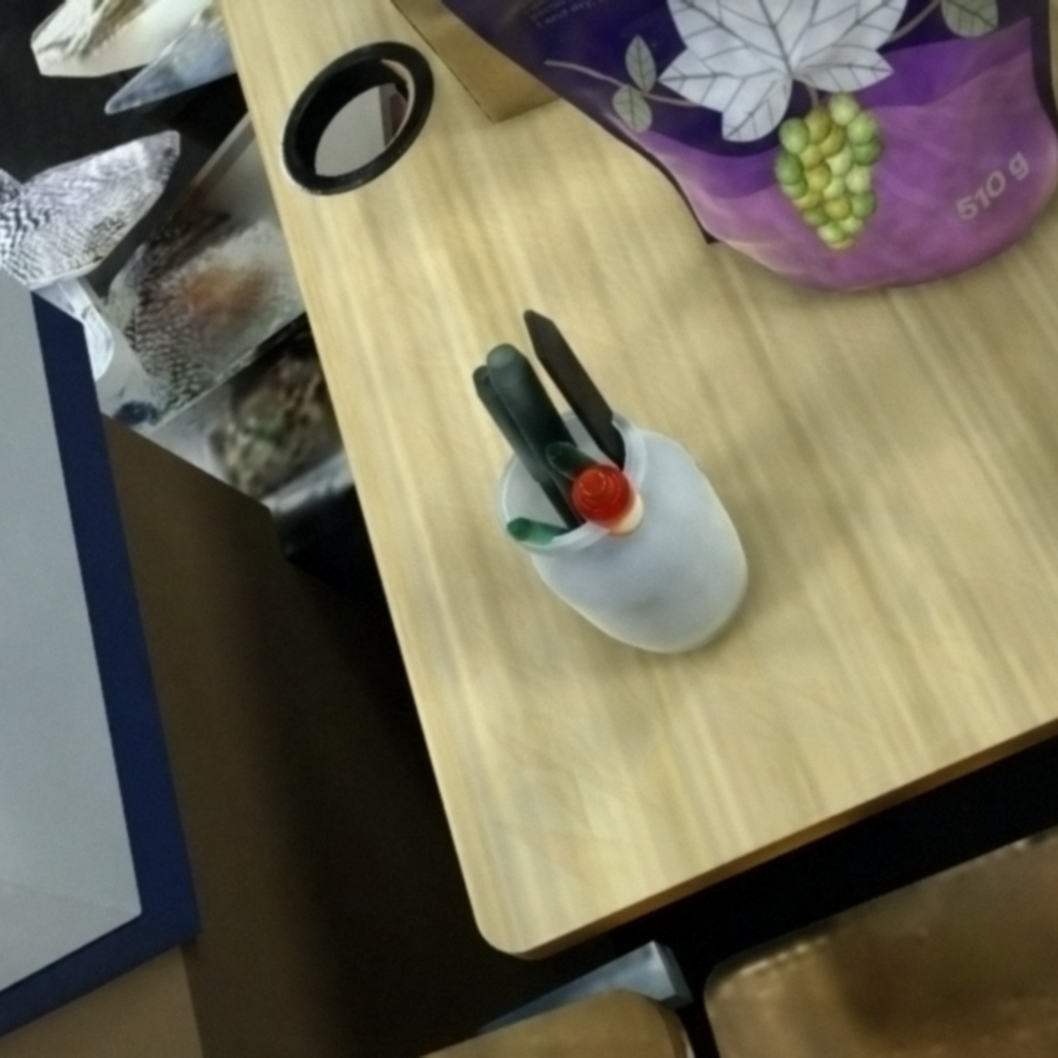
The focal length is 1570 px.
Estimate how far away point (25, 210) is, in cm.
144.1
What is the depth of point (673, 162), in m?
0.60
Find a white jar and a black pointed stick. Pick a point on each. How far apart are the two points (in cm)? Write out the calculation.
White jar: at (685, 545), depth: about 55.5 cm
Black pointed stick: at (589, 412), depth: about 53.0 cm
Difference in the image plane: about 5.9 cm
Depth difference = 55.5 - 53.0 = 2.5 cm
Straight-line distance = sqrt(difference in the image plane^2 + depth difference^2) = sqrt(5.9^2 + 2.5^2) = 6.4 cm
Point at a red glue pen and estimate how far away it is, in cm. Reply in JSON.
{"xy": [614, 512], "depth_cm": 52.0}
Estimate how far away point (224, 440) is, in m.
1.44
